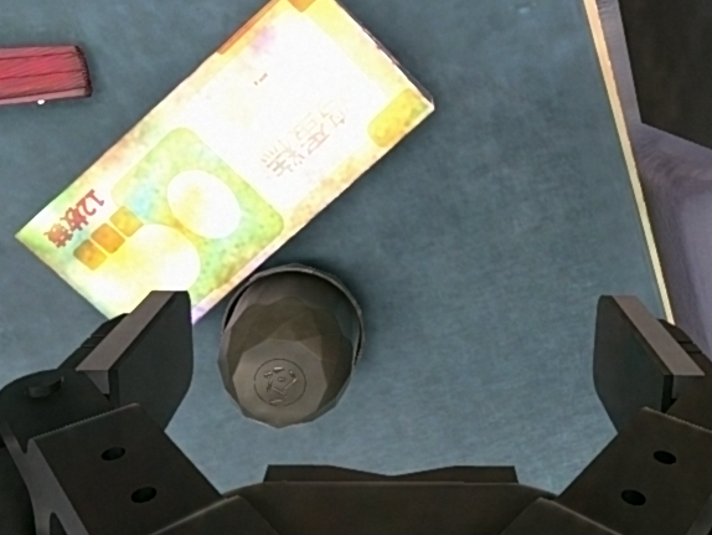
Input: Is the surface at x=431, y=212 positioned less than 15 centimeters from the arm's fingertips? Return JSON.
Output: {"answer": false}
Input: From the fingertips, how far forward (along the gripper axis) is the black faceted container seen at x=263, y=360? I need it in centimetres. Return JSON.
Output: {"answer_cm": 18.0}
Input: What's the vertical misalignment between the gripper heading and the black faceted container seen at x=263, y=360, seen in the wrist cam? I need it in centimetres. Return JSON. Use signs: + is up.
Output: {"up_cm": -10.0}
Input: In the gripper's own coordinates, how far up or down is the surface at x=169, y=89 from its approach axis? I need it in centimetres. Return JSON. Use signs: + is up.
Output: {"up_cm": 2.9}
Input: The black faceted container seen at x=263, y=360 on the left side of the tool? Return JSON.
Output: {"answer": true}
Input: If the gripper were to line up with the surface at x=169, y=89, would it shift left or right? Return JSON.
Output: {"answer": "left"}
